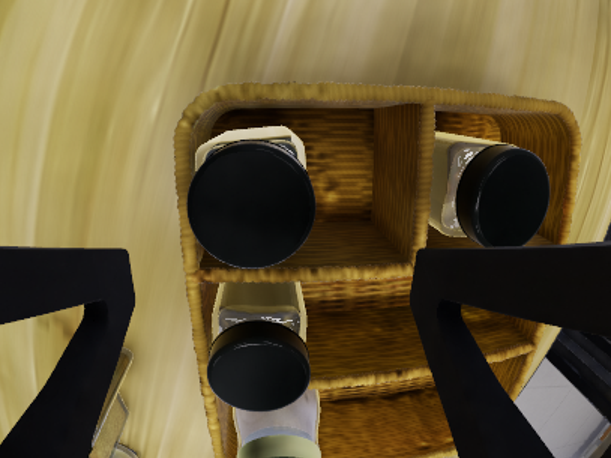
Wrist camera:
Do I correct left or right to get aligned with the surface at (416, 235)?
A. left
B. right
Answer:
B. right
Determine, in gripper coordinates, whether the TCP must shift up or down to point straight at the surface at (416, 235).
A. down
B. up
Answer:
A. down
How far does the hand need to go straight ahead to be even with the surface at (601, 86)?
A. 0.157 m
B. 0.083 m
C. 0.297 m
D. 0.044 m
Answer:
A. 0.157 m
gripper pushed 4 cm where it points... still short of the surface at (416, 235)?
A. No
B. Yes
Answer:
B. Yes
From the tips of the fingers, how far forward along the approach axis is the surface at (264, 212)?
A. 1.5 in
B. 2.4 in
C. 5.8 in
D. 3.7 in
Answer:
A. 1.5 in
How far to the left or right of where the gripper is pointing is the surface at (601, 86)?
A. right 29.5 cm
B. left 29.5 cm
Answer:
A. right 29.5 cm
